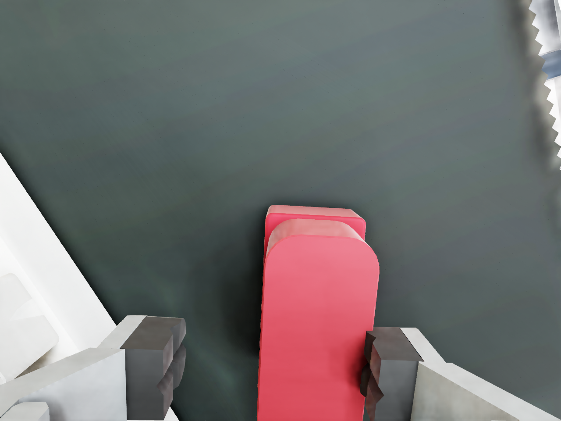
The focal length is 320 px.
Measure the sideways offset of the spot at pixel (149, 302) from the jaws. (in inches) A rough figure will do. 2 inches to the left
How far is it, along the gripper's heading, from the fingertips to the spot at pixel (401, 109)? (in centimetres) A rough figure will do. 3 centimetres
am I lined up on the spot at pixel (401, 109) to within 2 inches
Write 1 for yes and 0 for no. 0
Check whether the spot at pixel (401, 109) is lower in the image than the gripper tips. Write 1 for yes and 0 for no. 0
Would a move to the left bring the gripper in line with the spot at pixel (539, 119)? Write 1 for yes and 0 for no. 0
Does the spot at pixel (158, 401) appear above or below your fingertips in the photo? below
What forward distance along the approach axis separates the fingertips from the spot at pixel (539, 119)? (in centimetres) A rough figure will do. 3 centimetres
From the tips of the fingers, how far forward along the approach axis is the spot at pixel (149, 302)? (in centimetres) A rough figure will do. 3 centimetres
